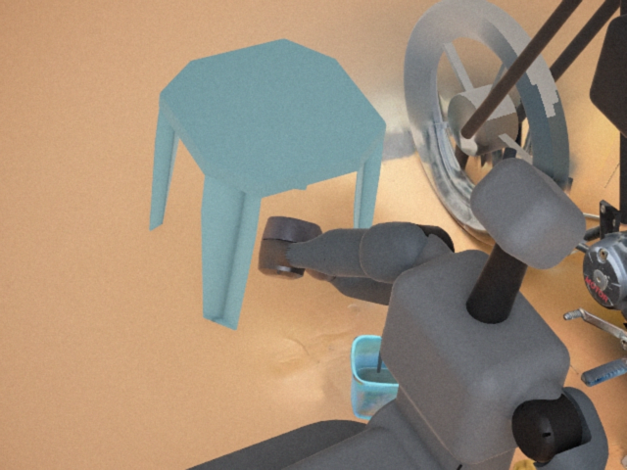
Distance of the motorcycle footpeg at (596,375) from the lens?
Close to 3.35 metres.

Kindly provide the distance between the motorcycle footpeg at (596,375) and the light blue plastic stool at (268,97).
About 0.92 metres apart.

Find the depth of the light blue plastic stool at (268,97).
I'd say 3.65 metres.

